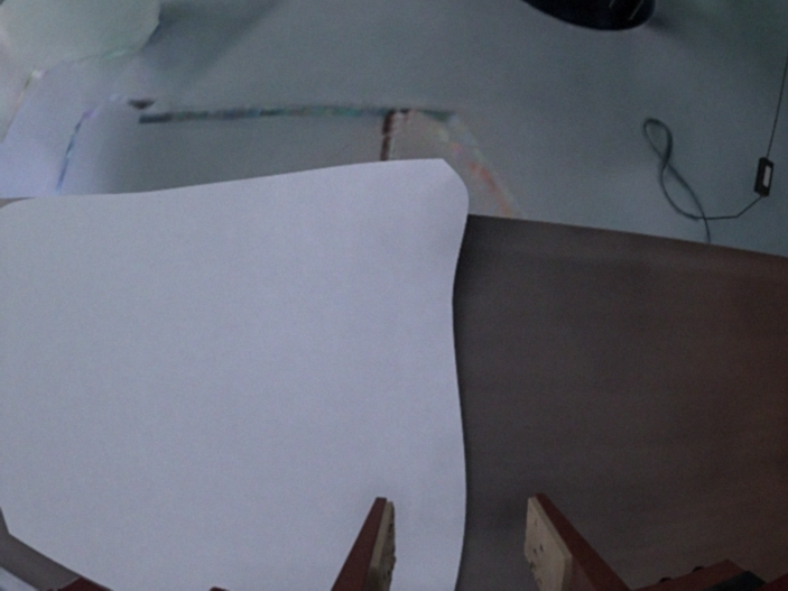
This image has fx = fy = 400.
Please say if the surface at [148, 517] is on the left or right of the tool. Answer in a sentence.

I'm going with left.

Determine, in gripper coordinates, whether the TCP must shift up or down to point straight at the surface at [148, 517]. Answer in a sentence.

To aim directly at the surface at [148, 517], the end effector must shift, in its own frame, down.

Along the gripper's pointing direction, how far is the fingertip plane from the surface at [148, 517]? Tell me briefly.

2.3cm in the pointing direction.

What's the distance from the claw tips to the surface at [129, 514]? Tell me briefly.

Around 15.9cm, I'd say.

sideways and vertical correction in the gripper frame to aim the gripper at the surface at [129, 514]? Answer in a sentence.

It's 15.4cm left and 3.1cm down in the gripper's frame.

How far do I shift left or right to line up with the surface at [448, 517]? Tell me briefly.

Looks like 0.3cm left.

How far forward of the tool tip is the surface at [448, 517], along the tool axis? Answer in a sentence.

That'd be 2.3cm.

